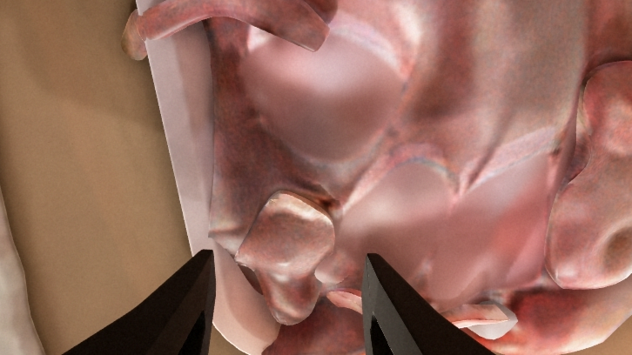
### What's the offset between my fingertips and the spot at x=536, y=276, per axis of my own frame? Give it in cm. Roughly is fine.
7 cm to the right, 2 cm down, 2 cm forward.

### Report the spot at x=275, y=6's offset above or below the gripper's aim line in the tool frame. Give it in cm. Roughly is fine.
6 cm up.

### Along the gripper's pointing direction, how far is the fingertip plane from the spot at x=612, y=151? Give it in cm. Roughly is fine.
2 cm.

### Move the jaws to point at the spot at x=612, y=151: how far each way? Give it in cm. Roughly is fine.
8 cm to the right, 2 cm up.

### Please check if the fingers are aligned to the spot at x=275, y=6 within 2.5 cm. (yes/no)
No.

